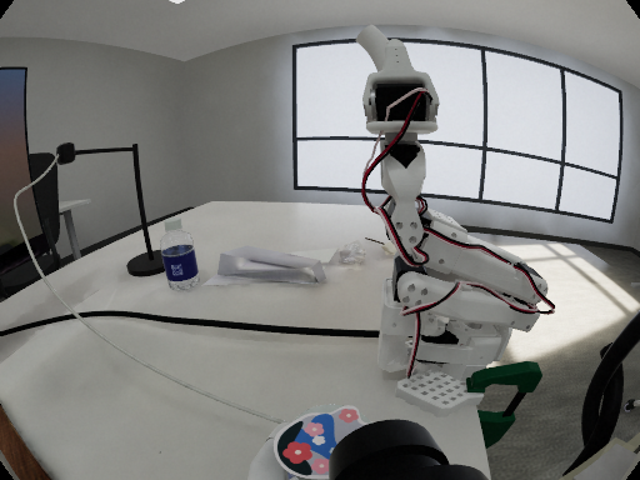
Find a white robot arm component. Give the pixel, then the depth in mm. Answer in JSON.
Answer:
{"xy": [398, 51], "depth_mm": 139}

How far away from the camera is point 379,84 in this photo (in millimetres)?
145

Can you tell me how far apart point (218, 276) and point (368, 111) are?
0.40 meters

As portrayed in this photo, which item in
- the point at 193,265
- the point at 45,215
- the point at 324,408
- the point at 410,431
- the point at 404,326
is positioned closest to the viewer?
the point at 410,431

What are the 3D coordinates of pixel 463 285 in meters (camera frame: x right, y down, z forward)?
(0.105, 0.034, 0.176)

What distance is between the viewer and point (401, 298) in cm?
18.1

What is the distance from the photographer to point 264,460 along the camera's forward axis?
0.222 feet

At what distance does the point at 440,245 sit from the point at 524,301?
0.344 ft

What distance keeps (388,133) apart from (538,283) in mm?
170

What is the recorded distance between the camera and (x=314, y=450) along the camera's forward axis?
64 mm

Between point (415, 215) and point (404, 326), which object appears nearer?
point (415, 215)

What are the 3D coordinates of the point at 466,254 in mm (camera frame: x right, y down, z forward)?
(105, 10, 171)

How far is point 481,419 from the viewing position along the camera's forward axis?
0.668 feet

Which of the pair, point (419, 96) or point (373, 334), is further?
point (373, 334)

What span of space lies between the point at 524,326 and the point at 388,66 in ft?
0.77

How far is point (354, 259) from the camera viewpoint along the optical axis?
20.02 inches

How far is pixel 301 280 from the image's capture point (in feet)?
1.42

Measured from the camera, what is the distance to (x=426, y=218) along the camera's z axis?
179 mm
